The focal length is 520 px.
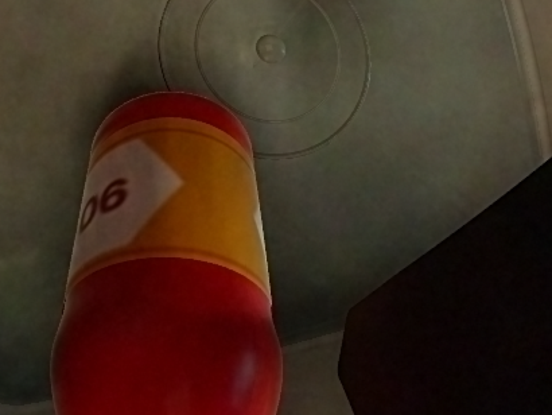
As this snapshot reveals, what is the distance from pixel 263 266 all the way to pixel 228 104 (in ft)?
0.184

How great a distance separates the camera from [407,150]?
0.140m

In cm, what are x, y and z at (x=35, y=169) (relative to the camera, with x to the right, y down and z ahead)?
(-5.5, -1.0, 11.1)

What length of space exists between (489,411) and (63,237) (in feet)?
0.331

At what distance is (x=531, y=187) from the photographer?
0.037 meters

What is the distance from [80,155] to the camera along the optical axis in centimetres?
11.4

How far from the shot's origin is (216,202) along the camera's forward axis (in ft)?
0.259

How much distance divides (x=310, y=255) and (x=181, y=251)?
6.7 cm

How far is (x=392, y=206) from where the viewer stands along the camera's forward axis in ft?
0.456

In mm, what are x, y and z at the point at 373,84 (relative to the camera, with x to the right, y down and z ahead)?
(27, -33, 136)

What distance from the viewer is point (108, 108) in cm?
11.6

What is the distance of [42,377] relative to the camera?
0.112m

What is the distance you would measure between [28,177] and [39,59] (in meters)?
0.028

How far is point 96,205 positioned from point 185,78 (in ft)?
0.172

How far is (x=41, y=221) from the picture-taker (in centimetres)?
11.2

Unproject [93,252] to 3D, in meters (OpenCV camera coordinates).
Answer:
(-0.026, 0.006, 0.071)

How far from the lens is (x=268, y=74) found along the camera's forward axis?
0.417 ft

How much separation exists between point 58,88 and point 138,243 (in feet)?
0.205
